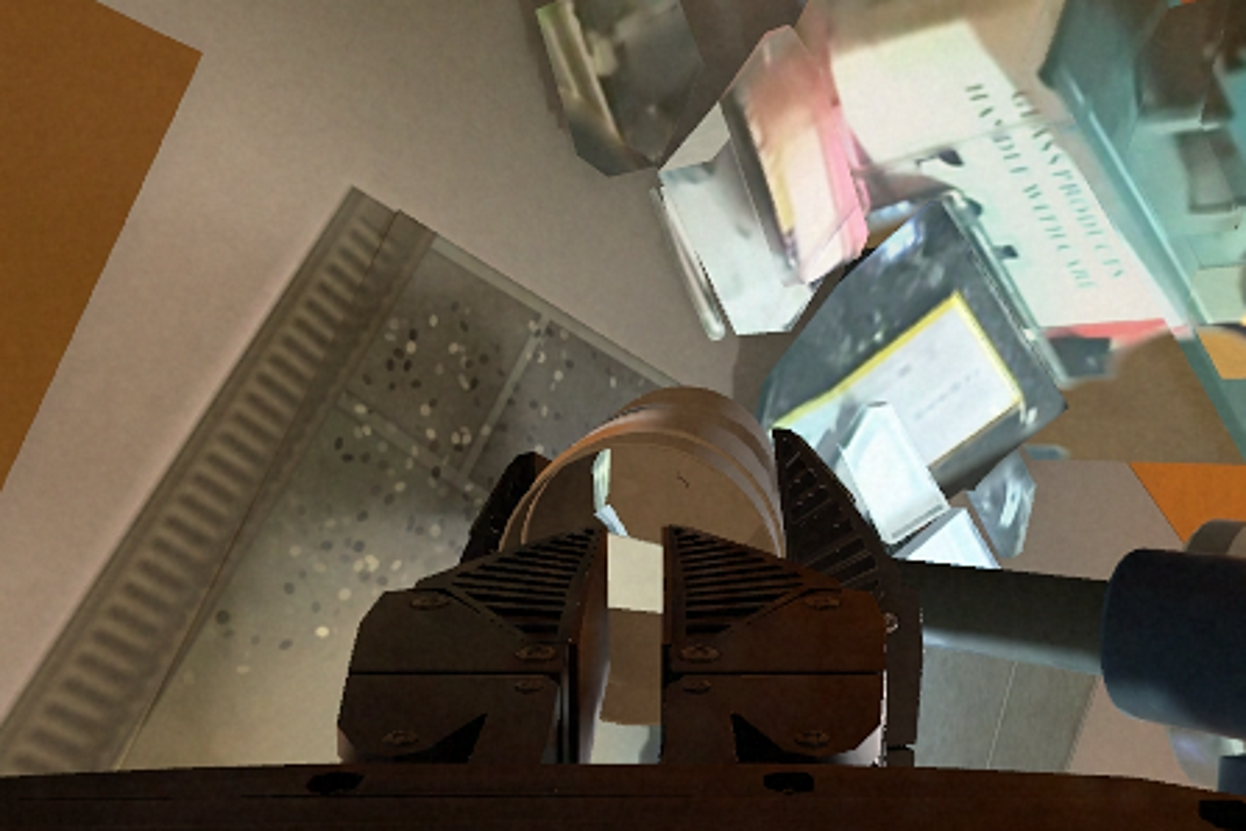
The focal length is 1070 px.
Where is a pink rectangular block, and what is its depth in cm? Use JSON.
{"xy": [806, 185], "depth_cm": 40.4}
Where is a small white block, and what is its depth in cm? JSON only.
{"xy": [731, 213], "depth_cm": 39.3}
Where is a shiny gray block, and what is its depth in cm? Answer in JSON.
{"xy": [625, 26], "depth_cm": 35.7}
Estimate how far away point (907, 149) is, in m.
0.429
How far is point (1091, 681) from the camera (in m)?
0.650
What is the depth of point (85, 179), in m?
0.262
